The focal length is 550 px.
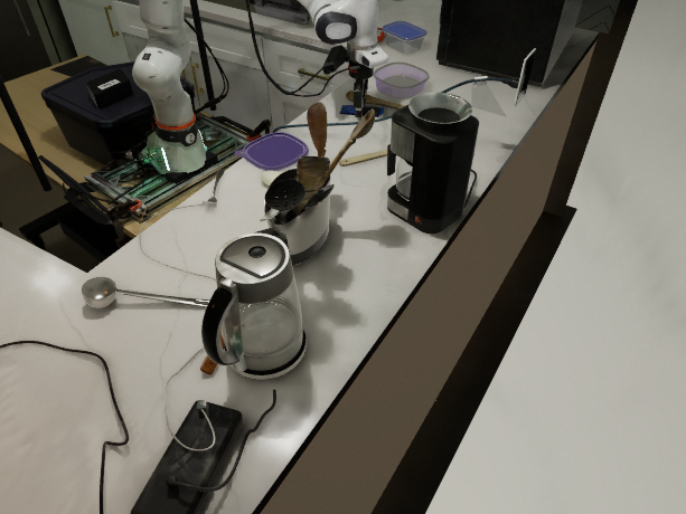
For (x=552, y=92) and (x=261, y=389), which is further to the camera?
(x=552, y=92)

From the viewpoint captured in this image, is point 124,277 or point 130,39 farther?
point 130,39

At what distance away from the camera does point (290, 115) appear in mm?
2493

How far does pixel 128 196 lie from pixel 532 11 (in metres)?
1.357

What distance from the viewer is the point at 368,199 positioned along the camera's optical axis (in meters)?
1.402

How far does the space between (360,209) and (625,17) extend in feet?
4.949

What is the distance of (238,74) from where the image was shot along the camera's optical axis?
250.8 cm

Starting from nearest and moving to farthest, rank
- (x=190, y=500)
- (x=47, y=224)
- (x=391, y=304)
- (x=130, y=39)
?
(x=190, y=500) < (x=391, y=304) < (x=47, y=224) < (x=130, y=39)

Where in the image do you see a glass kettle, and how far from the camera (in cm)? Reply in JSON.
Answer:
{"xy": [265, 287], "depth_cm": 87.3}

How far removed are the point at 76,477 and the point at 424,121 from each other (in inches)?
36.08

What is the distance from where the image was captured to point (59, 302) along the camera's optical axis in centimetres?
115.2

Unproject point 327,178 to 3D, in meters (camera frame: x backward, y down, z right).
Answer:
(-1.218, -0.175, -0.035)

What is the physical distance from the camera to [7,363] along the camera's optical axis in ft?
3.410

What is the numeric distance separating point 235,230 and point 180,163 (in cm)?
51.6

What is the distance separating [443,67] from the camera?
1.954 meters

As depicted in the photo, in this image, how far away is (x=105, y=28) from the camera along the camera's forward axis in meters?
2.842

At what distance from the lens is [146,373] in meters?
1.021

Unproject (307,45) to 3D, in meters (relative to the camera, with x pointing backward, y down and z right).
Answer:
(-2.226, -0.856, -0.144)

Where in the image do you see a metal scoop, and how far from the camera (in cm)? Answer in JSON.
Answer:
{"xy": [92, 288], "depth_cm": 115.3}

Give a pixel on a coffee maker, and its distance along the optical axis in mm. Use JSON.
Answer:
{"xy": [426, 154], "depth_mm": 1168}

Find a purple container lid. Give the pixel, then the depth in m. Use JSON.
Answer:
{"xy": [280, 145], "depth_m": 1.582}
